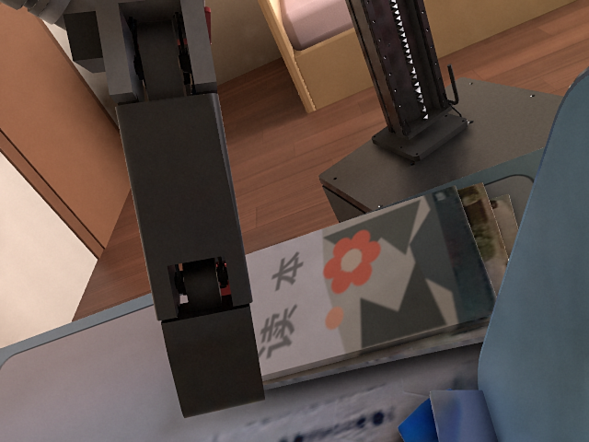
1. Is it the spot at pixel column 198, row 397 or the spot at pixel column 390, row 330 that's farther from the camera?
the spot at pixel column 390, row 330
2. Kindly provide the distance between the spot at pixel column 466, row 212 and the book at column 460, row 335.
about 131 mm
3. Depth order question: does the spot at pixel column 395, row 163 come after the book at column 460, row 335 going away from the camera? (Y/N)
Y
